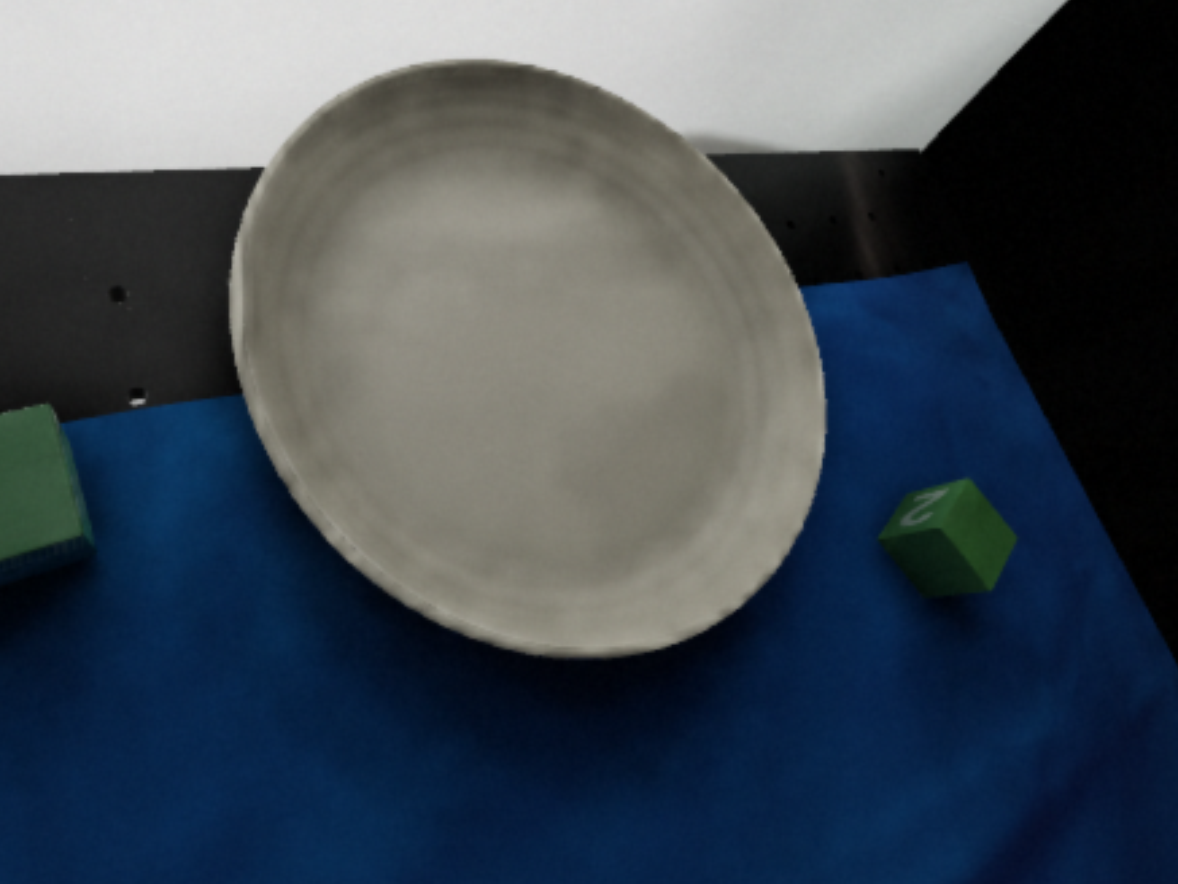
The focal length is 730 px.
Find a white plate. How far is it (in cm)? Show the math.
Pixel: (405, 284)
Opposite edges: (296, 128), (758, 589)
Apparent size = √((758 − 296)² + (589 − 128)²) = 653 px
Physical size ≈ 19.8 cm
Depth = focal length × physical size ÷ apparent size = 730 × 19.8 ÷ 653 = 22.1 cm
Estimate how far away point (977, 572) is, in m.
0.258
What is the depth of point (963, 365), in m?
0.352
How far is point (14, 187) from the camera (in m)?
0.199
